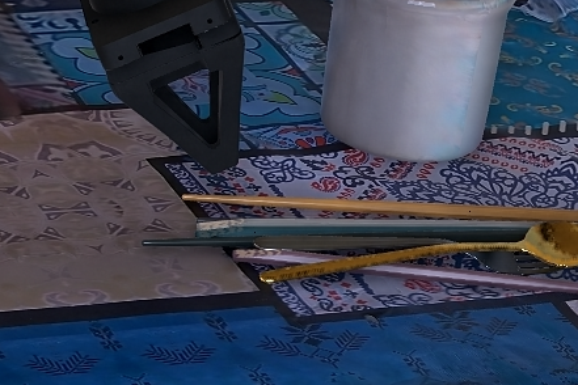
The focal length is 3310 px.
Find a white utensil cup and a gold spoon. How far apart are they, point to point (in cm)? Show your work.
White utensil cup: at (385, 77), depth ≈ 168.9 cm
Gold spoon: at (548, 244), depth ≈ 161.1 cm
Difference across the image ≈ 11.1 cm
Depth difference = 168.9 - 161.1 = 7.8 cm
Distance = √(difference across the image² + depth difference²) = √(11.1² + 7.8²) = 13.6 cm
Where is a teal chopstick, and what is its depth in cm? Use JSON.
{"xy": [227, 231], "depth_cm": 159.6}
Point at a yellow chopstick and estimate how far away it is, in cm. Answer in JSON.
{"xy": [522, 212], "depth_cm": 165.5}
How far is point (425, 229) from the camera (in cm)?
161.6
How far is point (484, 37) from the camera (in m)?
1.69
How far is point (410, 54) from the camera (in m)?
1.68
